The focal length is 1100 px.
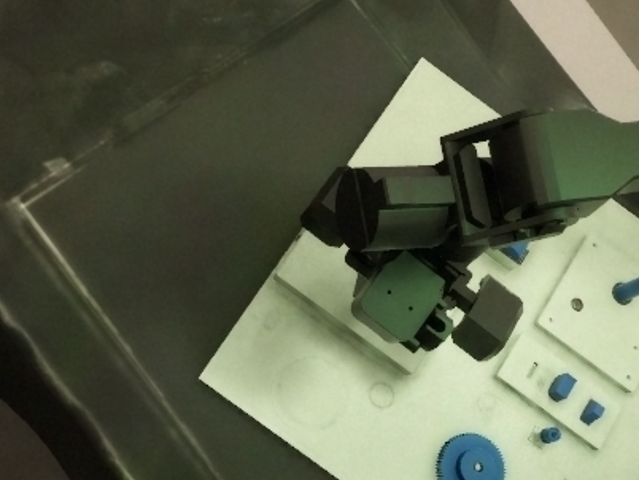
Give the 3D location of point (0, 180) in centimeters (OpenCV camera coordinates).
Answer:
(-27.3, -5.2, 92.5)

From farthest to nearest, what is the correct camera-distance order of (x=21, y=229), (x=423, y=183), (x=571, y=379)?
(x=571, y=379)
(x=21, y=229)
(x=423, y=183)

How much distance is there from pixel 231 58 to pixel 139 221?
18.4 centimetres

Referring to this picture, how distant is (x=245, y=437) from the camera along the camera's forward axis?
926 mm

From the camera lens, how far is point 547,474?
991 mm

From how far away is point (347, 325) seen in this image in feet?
3.15

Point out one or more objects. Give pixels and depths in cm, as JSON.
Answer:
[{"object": "large blue gear", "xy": [463, 472], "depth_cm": 94.6}]

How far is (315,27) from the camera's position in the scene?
105.6cm

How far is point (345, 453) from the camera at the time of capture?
0.94 m

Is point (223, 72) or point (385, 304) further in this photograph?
point (223, 72)

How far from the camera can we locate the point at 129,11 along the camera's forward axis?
3.293 feet

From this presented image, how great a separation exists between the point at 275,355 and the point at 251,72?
0.877 feet

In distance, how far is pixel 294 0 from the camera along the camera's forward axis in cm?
105.7

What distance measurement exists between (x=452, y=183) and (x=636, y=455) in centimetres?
41.7

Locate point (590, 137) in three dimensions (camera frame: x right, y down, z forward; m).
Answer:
(0.171, -0.065, 0.719)

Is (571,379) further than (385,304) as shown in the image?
Yes

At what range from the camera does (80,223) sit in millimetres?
935

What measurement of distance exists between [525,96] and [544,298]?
0.20 m
